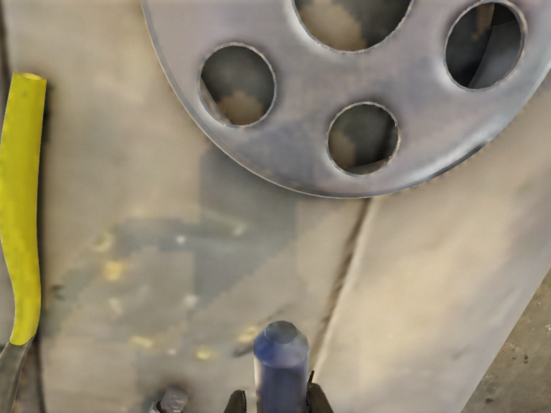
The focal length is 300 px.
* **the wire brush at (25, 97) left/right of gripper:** left
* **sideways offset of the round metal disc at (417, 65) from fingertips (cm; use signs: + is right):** +3.4
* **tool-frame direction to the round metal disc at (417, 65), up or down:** up
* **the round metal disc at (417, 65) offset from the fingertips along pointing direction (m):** 0.013
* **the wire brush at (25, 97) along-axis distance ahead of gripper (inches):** 1.4
